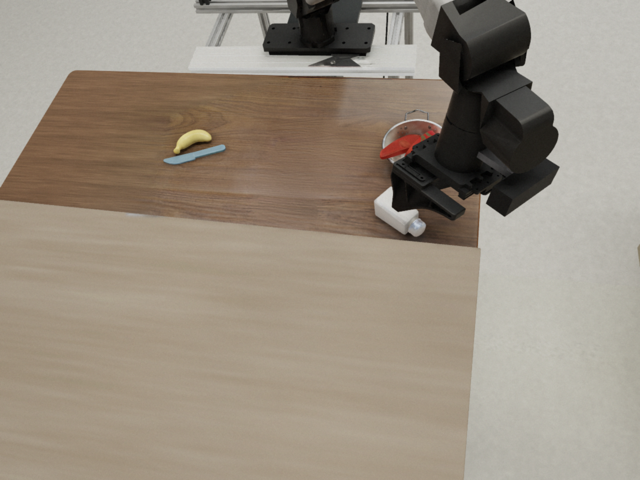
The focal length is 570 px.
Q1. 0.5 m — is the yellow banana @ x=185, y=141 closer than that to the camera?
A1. No.

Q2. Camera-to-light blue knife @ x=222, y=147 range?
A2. Roughly 0.938 m.

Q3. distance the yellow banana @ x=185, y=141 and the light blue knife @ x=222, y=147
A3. Roughly 0.062 m.

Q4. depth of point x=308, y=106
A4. Roughly 0.969 m.

